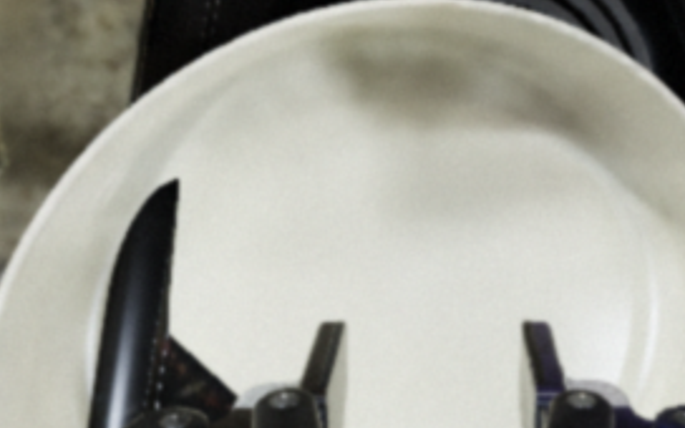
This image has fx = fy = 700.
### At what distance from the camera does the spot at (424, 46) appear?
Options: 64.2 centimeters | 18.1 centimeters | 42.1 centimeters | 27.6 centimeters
27.6 centimeters

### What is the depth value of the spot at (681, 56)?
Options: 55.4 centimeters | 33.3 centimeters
33.3 centimeters

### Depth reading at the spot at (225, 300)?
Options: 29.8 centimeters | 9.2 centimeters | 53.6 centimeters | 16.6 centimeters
29.8 centimeters

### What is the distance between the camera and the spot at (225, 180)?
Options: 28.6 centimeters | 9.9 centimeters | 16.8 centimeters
28.6 centimeters

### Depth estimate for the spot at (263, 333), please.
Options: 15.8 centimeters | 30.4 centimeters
30.4 centimeters

